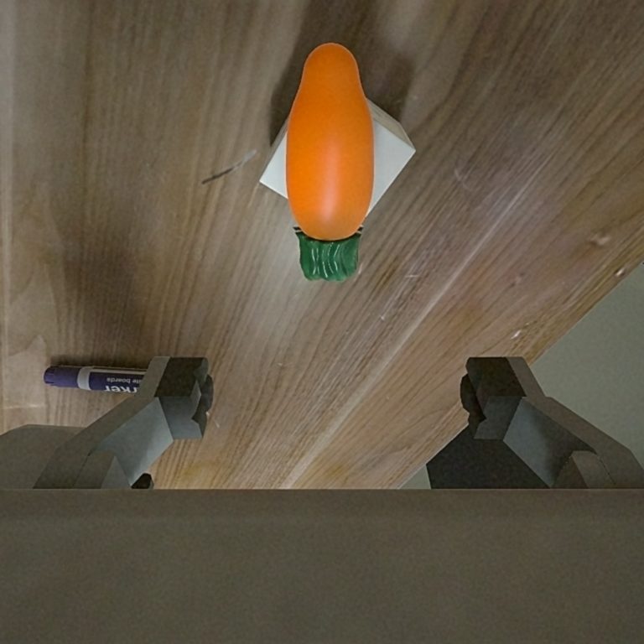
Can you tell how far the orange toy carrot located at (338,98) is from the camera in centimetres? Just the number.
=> 15.0
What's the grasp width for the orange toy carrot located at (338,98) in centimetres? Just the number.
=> 3.5
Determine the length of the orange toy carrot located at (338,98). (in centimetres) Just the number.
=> 9.2
